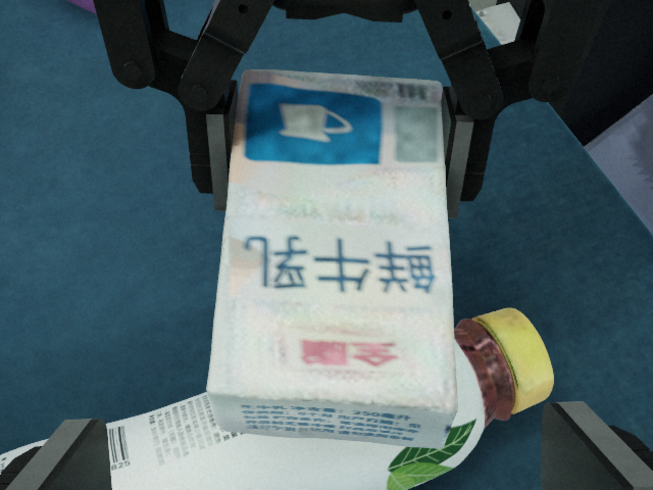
how far between the surface at (603, 438) and the surface at (204, 116)
Answer in a sentence.
The segment joining the surface at (603, 438) and the surface at (204, 116) has a length of 14.4 centimeters.
Out of the surface at (603, 438) and the surface at (310, 9), which one is the farther away? Answer in a sentence.
Seen from the camera, of the surface at (603, 438) and the surface at (310, 9) the further one is the surface at (310, 9).
Estimate depth: the surface at (277, 316). Answer in a sentence.
Relative to the camera, the surface at (277, 316) sits at a depth of 19.2 centimeters.
The surface at (310, 9) to the surface at (257, 431), how far? Answer in a sentence.
A string stretched from the surface at (310, 9) to the surface at (257, 431) would measure 11.8 centimeters.
Which sits in front relative to the camera, the surface at (257, 431) or the surface at (456, 437)? Answer in a sentence.
Of the two, the surface at (257, 431) and the surface at (456, 437), the one nearest the camera is the surface at (257, 431).
How far away does the surface at (417, 435) sit from the point where this was shot? Answer in a sentence.
The surface at (417, 435) is at a depth of 20.2 centimeters.
How much distance lies between the surface at (417, 435) and the surface at (277, 316), point to point? Answer in a sentence.
distance from the surface at (417, 435) to the surface at (277, 316) is roughly 5.2 centimeters
